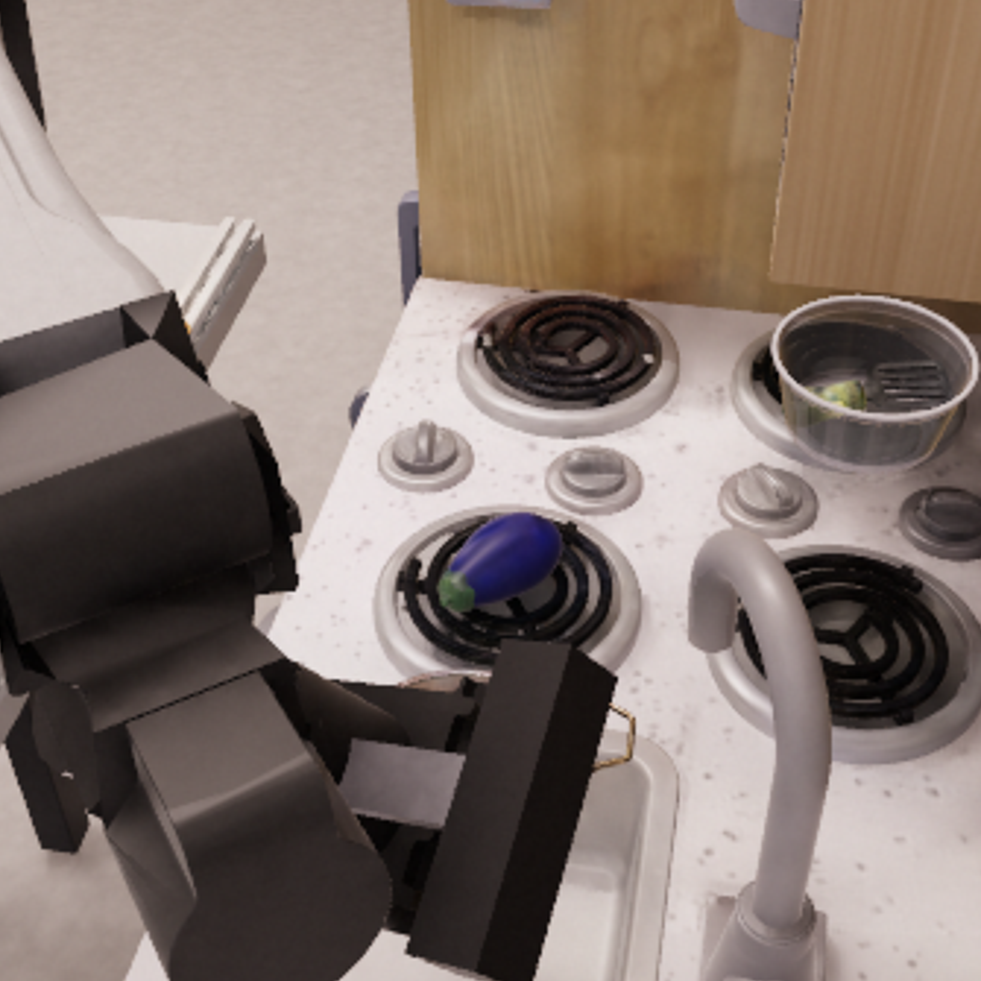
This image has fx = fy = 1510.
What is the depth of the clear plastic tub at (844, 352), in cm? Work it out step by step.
True span ≈ 10.2 cm
Edge pixels: (782, 385), (975, 385)
Span in the image = 975 − 782 = 193 px
Distance from the camera = focal length × true span ÷ span in the image = 1510 × 10.2 ÷ 193 = 79.8 cm
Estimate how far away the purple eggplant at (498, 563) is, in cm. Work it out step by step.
True span ≈ 3.8 cm
Edge pixels: (480, 527), (515, 597)
Span in the image = √((515 − 480)² + (597 − 527)²) = 78 px
Distance from the camera = focal length × true span ÷ span in the image = 1510 × 3.8 ÷ 78 = 73.6 cm
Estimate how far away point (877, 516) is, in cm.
81.0
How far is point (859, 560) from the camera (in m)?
0.76
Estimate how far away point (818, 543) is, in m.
0.80
